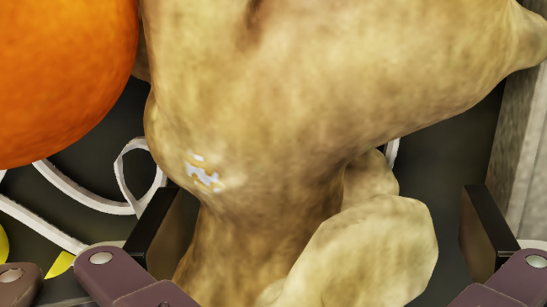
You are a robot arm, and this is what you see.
I need to center on the white cord located at (73, 188). Shift left or right?
a: right
b: left
b
How far ahead along the tool axis is the white cord located at (73, 188) from the TCP? I need it in m.
0.015 m
